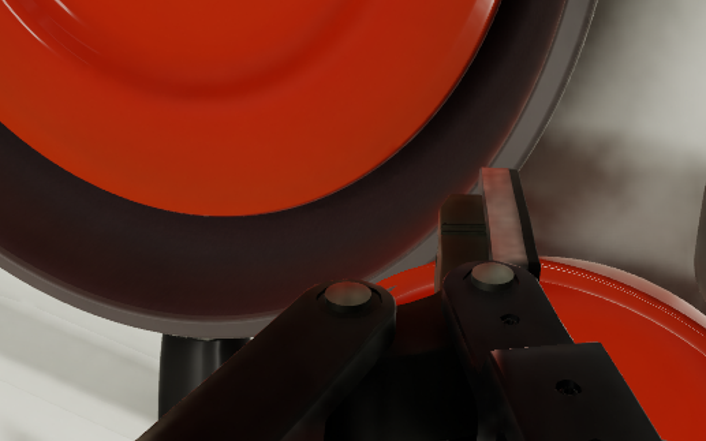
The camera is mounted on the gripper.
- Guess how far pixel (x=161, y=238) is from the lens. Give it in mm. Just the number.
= 350
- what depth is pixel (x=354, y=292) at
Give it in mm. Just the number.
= 120
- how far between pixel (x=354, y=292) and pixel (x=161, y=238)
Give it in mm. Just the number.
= 240
